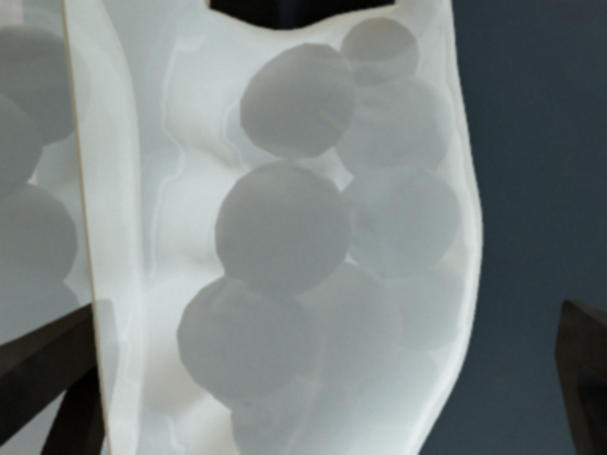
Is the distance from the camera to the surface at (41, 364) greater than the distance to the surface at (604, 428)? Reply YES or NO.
NO
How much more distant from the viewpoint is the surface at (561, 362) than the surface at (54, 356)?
3.1 cm
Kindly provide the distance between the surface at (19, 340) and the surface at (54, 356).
0.6 cm
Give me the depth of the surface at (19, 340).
13.2 cm
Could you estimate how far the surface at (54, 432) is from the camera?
14.9 cm
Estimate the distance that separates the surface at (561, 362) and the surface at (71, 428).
9.5 cm
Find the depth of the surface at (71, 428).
14.9 cm
